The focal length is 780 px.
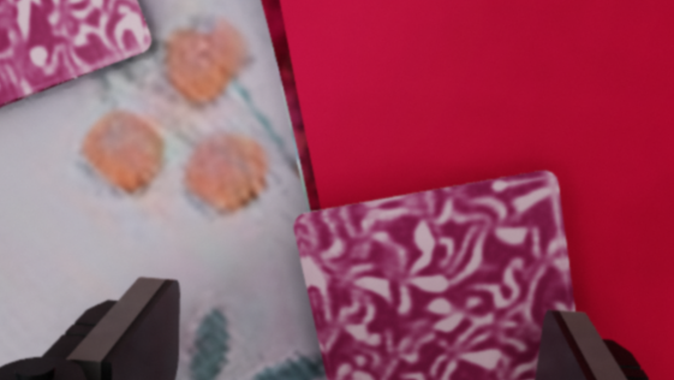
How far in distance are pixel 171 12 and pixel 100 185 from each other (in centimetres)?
4.5

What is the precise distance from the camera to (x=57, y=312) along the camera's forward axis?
200 millimetres

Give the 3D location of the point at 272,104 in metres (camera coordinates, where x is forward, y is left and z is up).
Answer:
(0.186, 0.015, 0.020)

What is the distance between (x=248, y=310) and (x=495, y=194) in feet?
0.23

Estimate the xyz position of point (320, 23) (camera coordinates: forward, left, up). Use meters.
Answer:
(0.161, 0.003, 0.034)

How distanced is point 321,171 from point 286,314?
44 millimetres

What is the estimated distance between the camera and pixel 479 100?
163 mm

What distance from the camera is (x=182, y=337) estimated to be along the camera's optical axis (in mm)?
199

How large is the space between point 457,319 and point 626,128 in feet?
0.18

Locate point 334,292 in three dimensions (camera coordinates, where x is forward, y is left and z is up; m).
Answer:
(0.172, 0.000, -0.022)

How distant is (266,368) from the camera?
0.20 metres

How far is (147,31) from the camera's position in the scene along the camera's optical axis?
0.592ft

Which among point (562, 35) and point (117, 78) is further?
point (117, 78)

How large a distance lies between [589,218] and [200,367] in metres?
0.10

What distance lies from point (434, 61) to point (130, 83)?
7.4cm

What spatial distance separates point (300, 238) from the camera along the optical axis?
0.17 metres

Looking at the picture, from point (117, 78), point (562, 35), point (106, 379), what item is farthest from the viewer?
point (117, 78)

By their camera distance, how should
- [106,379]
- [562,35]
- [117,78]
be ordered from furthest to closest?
[117,78] > [562,35] > [106,379]

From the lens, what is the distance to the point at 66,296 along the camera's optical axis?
19.9cm

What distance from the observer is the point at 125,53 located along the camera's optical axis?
0.18 metres

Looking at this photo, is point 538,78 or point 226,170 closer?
point 538,78

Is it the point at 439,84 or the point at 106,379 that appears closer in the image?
the point at 106,379

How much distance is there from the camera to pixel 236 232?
19.3cm
